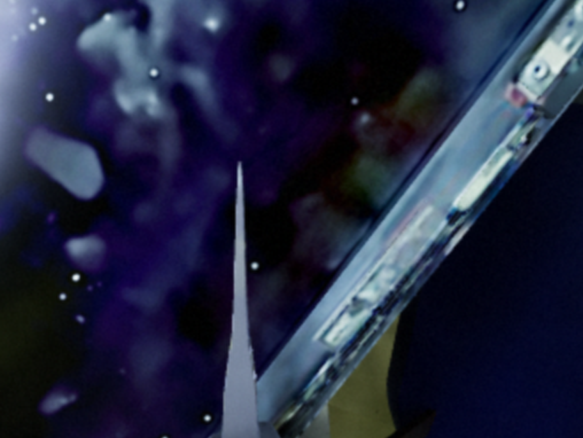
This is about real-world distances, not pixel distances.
the point at (358, 128) ↔ the point at (307, 23) distance - 3 centimetres
estimated depth of the point at (569, 300) - 55 centimetres
distance between the point at (84, 190) and the point at (569, 300) - 63 centimetres
